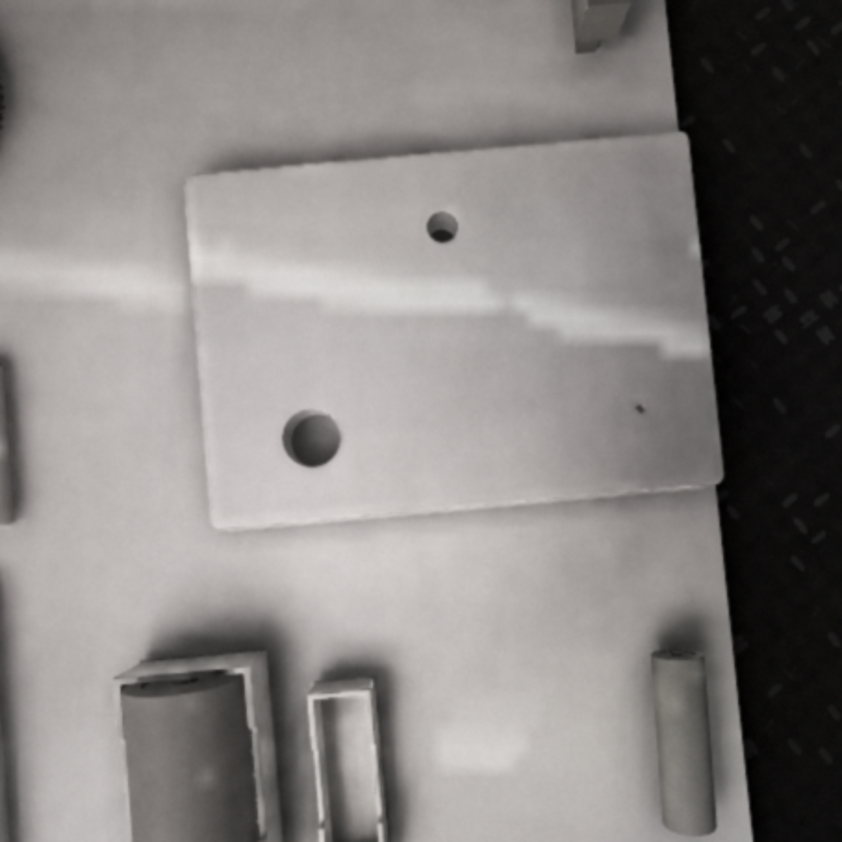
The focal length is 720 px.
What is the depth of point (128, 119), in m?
0.227
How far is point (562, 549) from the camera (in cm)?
22.2
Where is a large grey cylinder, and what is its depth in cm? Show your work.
Position in the image: (162, 718)
Opposite edges: (129, 802), (253, 793)
Apparent size = √((253 - 129)² + (802 - 793)²) = 124 px
True size ≈ 3.2 cm
Distance from the camera = focal length × true size / apparent size = 720 × 3.2 / 124 = 18.6 cm
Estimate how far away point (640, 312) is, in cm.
21.1
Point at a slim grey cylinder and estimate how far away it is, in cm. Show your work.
Position in the image: (683, 816)
Opposite edges: (677, 649), (690, 836)
Apparent size = √((690 - 677)² + (836 - 649)²) = 187 px
True size ≈ 5.2 cm
Distance from the camera = focal length × true size / apparent size = 720 × 5.2 / 187 = 20.0 cm
